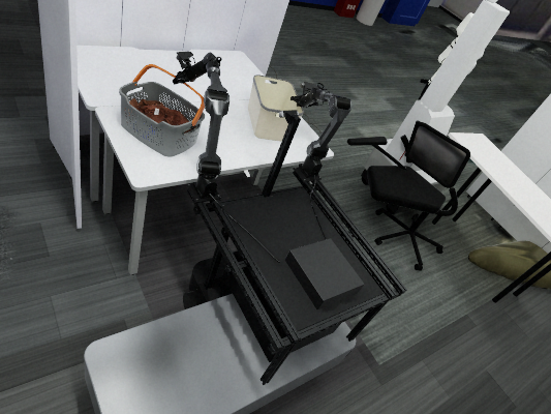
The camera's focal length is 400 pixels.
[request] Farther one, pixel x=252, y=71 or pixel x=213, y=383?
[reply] Pixel x=252, y=71 is further.
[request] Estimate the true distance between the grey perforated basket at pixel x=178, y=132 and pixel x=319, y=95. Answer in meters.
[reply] Looks like 0.72 metres.
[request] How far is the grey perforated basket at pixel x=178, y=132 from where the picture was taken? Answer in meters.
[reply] About 1.87 metres.
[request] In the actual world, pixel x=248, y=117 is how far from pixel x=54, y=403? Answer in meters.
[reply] ~1.72 metres
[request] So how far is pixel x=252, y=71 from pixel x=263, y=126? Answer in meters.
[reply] Around 0.79 metres.
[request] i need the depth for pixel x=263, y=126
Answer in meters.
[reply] It's roughly 2.24 metres from the lens.
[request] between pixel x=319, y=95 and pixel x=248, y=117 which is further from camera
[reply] The farther one is pixel x=248, y=117.
